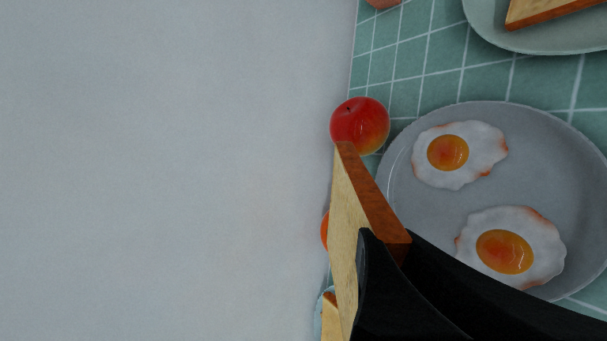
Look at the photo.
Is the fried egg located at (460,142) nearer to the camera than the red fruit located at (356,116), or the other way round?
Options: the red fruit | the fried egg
the fried egg
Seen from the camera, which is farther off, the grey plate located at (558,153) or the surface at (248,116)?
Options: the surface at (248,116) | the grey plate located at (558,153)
the surface at (248,116)
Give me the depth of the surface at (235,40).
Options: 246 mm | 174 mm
246 mm
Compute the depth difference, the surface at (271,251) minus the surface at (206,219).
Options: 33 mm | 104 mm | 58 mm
58 mm
